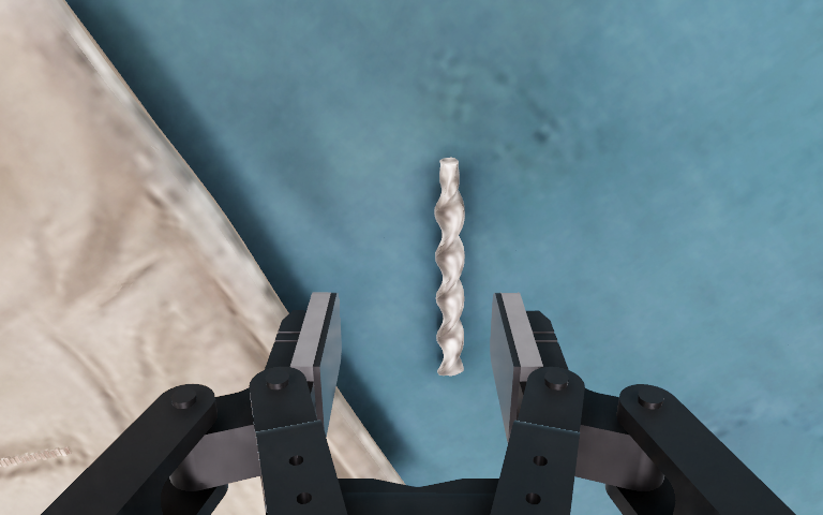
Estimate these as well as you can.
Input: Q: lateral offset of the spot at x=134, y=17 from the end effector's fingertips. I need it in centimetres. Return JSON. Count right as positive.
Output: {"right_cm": -8}
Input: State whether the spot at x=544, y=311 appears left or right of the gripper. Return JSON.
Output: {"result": "right"}
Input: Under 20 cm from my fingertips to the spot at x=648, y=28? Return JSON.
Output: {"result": true}
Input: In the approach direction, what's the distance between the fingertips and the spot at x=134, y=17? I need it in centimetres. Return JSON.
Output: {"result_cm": 4}
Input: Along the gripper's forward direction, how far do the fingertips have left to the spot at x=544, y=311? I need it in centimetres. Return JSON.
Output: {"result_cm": 5}
